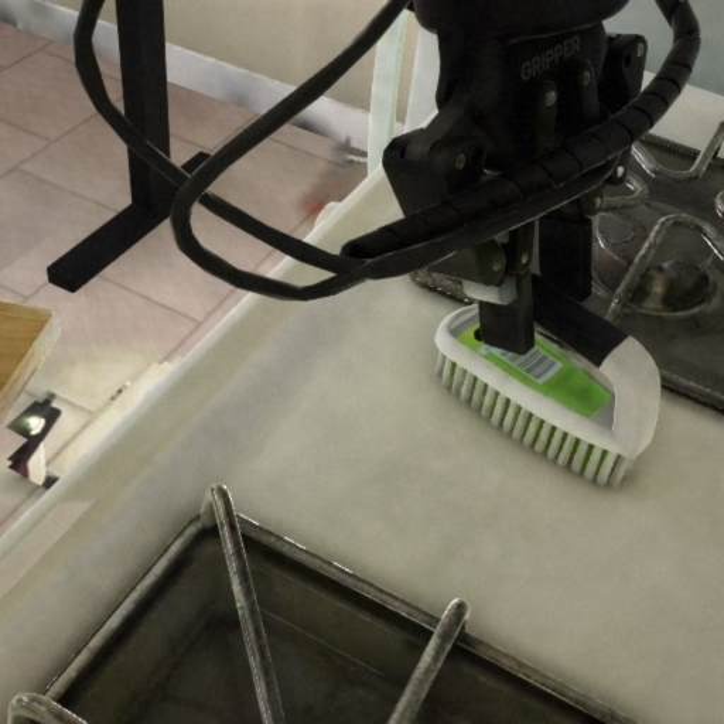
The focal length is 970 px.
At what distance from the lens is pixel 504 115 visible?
0.33m

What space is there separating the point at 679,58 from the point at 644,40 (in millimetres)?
46

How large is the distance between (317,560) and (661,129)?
0.42m

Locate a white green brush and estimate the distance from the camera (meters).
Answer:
[631,413], 0.385 meters

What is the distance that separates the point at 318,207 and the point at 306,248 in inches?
72.10

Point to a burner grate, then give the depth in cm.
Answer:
[215,497], 34.7 cm

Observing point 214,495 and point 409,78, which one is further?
point 409,78

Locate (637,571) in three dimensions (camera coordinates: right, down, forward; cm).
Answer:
(11.0, 8.4, 38.7)

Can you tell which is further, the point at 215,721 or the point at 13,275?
the point at 13,275

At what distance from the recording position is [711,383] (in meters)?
0.50

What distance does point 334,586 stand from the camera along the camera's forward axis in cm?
36.6

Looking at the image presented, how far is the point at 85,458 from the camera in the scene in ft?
1.26

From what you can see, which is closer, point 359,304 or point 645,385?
point 645,385

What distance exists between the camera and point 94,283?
183.5 centimetres

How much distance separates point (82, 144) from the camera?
216.1 centimetres

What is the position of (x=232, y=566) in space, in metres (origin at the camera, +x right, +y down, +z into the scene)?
(-0.044, 0.069, 0.327)

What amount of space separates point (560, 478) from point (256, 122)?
0.803ft

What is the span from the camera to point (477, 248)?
0.33 metres

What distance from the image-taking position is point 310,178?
2154 millimetres
